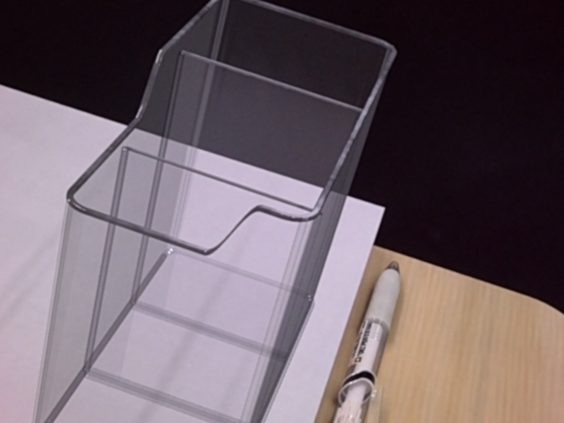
How do pixel 404,309 and pixel 87,3 compare, which is closer to the camera? Answer in JSON.
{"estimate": "pixel 404,309"}
In this image, which is closer: the white pen seen at 363,369 or pixel 469,65? Answer in JSON.
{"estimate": "white pen seen at 363,369"}
Depth to pixel 493,288, please. Measure in feet. Answer in JSON.
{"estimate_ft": 1.7}
depth of pixel 406,181
Measure in feet. Answer in JSON.
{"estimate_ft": 4.8}
How far into the scene is pixel 498,24, counting from the camera? Measure in feet. Answer in JSON.
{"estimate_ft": 4.5}
what is distance of pixel 86,76 to the camera
Measure in feet. Answer in JSON.
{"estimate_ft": 5.0}
